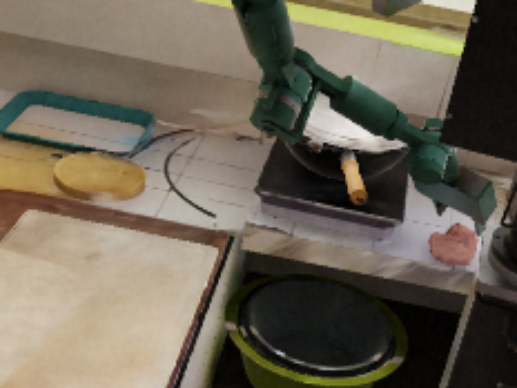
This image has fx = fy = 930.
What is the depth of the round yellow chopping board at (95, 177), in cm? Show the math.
True span ~ 17.9 cm
Opposite edges: (53, 177), (146, 177)
Apparent span = 146 - 53 = 93 px
Depth = focal length * true span / apparent span = 930 * 17.9 / 93 = 179.0 cm
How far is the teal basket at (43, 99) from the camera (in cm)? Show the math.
True span ~ 31.7 cm
Opposite edges: (0, 109), (146, 139)
Apparent span = sqrt((146 - 0)**2 + (139 - 109)**2) = 149 px
Depth = focal length * true span / apparent span = 930 * 31.7 / 149 = 197.9 cm
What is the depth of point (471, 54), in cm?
96.0
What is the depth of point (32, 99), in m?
2.099
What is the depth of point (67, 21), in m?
1.974
